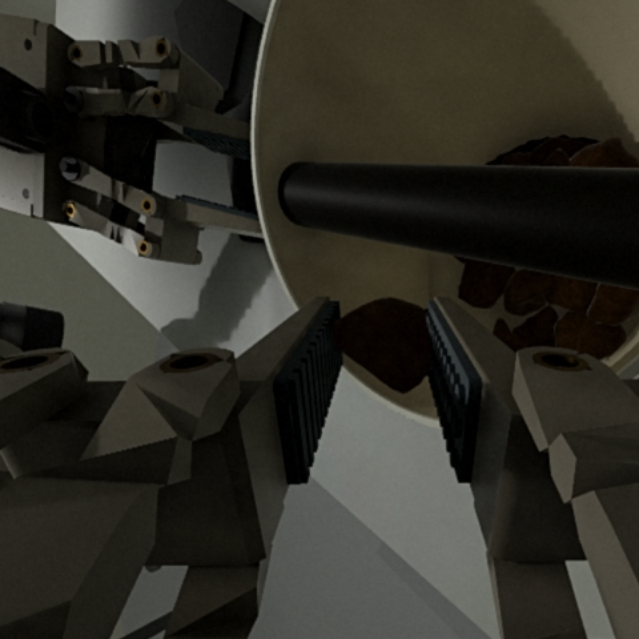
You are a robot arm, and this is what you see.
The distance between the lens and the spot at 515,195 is three inches.
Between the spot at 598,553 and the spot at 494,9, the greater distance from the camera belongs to the spot at 494,9.
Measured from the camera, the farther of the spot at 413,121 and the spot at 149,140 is the spot at 149,140.
